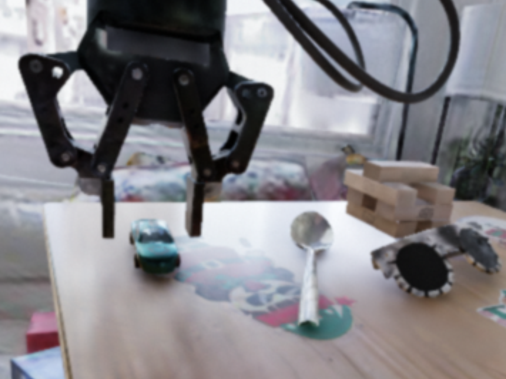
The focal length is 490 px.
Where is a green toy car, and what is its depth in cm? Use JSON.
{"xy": [156, 240], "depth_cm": 31.6}
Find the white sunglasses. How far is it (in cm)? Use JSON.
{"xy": [414, 268], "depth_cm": 33.5}
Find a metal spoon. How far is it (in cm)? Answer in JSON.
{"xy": [314, 234], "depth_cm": 40.0}
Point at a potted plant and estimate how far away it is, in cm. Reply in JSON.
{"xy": [463, 190], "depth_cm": 198.9}
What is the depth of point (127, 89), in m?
0.27
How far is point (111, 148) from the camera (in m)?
0.28
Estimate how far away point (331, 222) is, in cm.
46.0
